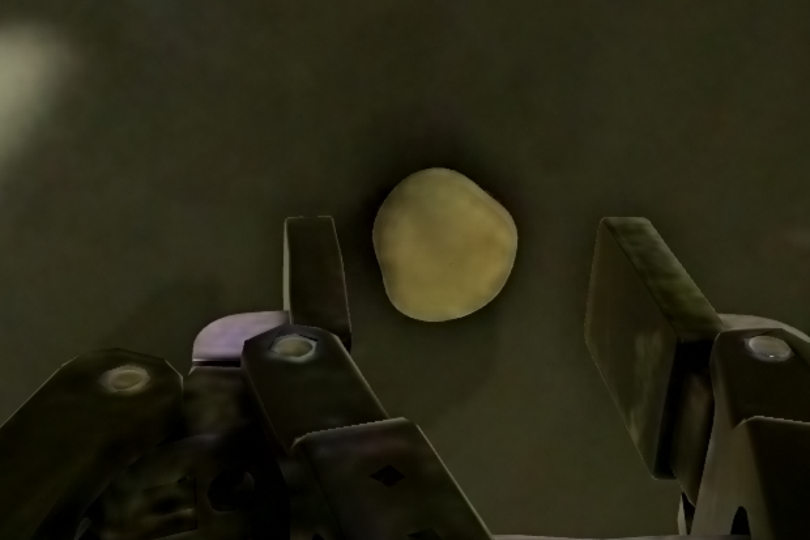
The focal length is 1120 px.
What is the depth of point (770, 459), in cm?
10.0
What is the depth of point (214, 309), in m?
0.191
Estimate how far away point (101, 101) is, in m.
0.175
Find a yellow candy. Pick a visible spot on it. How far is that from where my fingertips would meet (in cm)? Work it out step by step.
Where the fingertips would meet: at (458, 274), depth ≈ 17.3 cm
Yellow candy: at (427, 221), depth ≈ 17.3 cm
Forward = object depth − fingertip depth = 17.3 − 17.3 = 0.0 cm
Right of the fingertips ≈ -0.5 cm
Down from the fingertips ≈ -0.8 cm
Straight-line distance = √(forward² + right² + down²) = √(0.0² + (-0.5)² + (-0.8)²) = 0.9 cm
